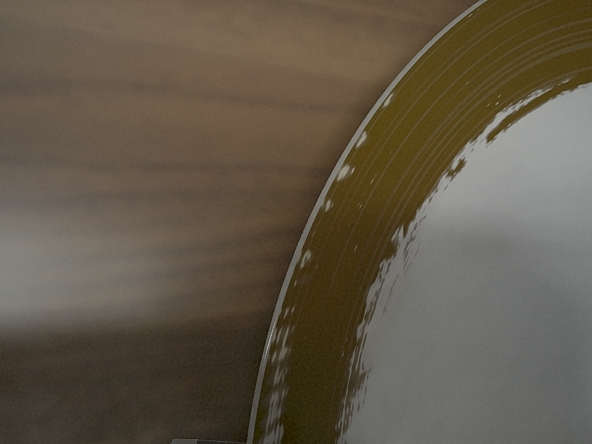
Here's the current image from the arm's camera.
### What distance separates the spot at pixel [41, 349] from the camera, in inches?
3.3

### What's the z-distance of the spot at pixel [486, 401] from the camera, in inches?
4.3

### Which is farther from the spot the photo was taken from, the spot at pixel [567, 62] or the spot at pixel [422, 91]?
spot at pixel [567, 62]

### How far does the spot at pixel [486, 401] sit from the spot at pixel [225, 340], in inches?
2.8

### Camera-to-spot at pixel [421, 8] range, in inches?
4.6

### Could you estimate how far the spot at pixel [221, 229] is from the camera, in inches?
3.8

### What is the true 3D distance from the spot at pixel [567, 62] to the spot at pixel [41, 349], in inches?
5.9

